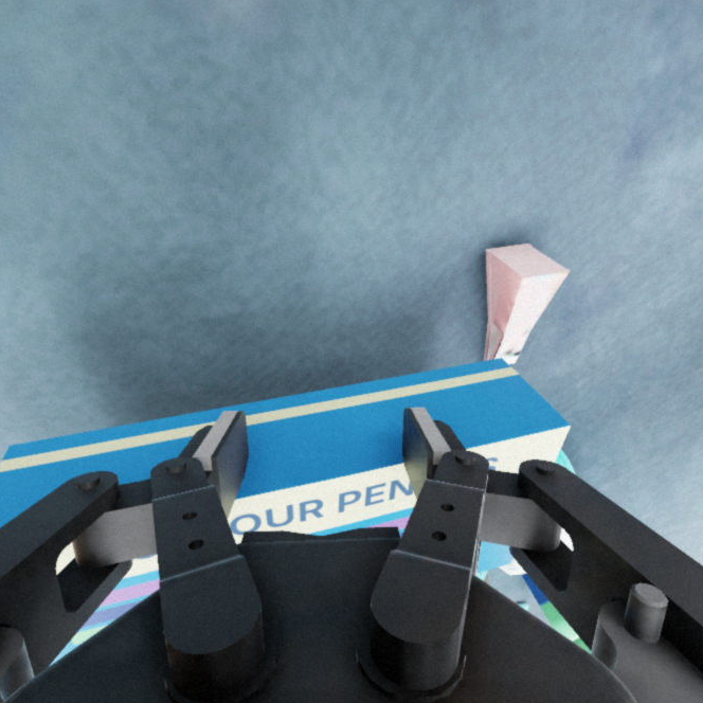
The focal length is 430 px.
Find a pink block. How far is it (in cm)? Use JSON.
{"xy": [515, 294], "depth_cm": 21.7}
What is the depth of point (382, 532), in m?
0.086
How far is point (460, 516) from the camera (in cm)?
7.9
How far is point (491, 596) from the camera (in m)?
0.069
